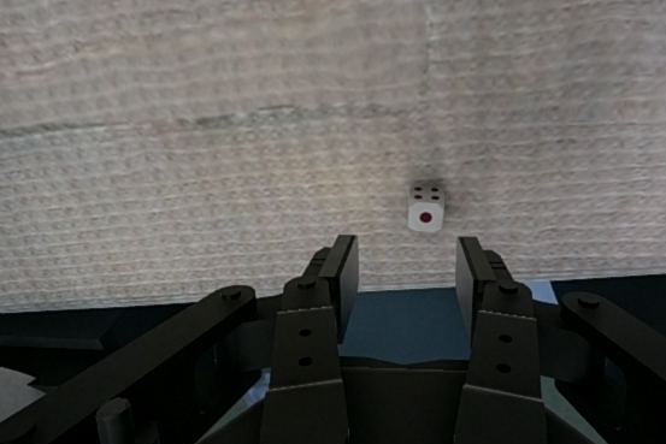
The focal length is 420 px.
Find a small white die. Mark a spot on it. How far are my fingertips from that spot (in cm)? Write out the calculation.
Where the fingertips would meet: pixel (406, 266), depth ~ 15.3 cm
Small white die: pixel (420, 218), depth ~ 19.1 cm
Forward = object depth - fingertip depth = 19.1 - 15.3 = 3.8 cm
Right of the fingertips ~ 0.8 cm
Down from the fingertips ~ -1.3 cm
Distance = sqrt(forward**2 + right**2 + down**2) = sqrt(3.8**2 + 0.8**2 + (-1.3)**2) = 4.1 cm
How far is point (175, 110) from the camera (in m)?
0.19
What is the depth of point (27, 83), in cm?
19.5
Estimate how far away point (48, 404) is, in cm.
7.3
